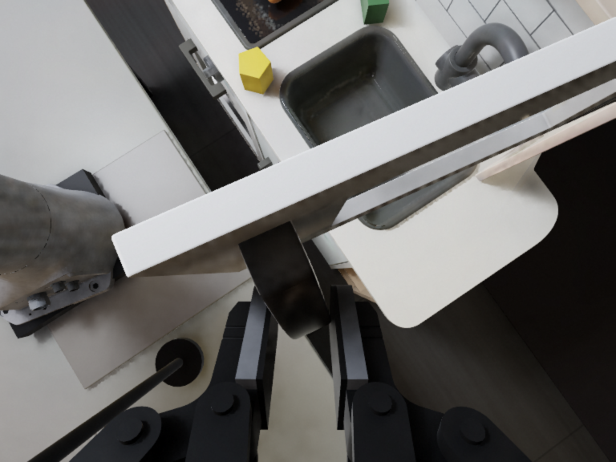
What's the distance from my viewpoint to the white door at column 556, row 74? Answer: 7.0 cm
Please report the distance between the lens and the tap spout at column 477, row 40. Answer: 38.2 cm
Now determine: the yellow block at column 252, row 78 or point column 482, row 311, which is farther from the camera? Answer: point column 482, row 311
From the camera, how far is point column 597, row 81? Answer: 8.6 cm
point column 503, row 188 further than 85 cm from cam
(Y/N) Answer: N
